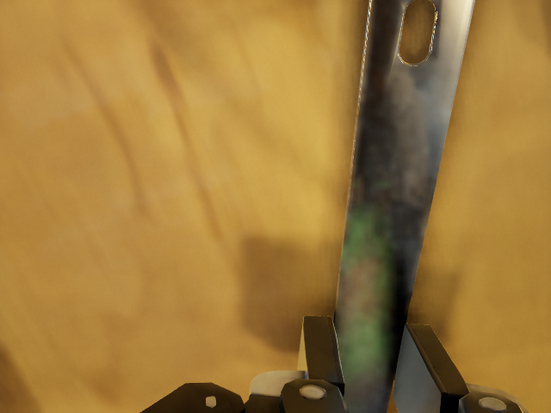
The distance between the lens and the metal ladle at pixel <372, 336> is 16.7 cm.
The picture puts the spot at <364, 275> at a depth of 16.0 cm.
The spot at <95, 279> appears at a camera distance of 17.4 cm.
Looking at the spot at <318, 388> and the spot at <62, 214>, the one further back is the spot at <62, 214>.
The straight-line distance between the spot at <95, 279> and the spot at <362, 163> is 7.7 cm.
